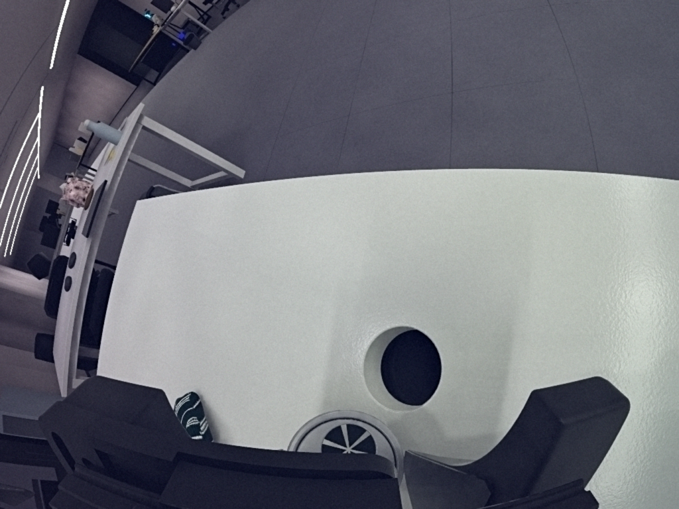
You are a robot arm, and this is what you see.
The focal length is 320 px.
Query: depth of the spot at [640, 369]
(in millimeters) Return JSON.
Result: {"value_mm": 101}
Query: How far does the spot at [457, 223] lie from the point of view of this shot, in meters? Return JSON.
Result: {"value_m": 0.186}
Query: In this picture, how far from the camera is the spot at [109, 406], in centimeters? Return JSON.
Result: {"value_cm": 4.0}
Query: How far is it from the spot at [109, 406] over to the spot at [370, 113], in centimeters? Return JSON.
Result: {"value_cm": 144.5}
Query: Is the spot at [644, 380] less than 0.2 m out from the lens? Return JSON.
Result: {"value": true}
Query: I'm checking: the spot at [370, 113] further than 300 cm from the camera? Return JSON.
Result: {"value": false}
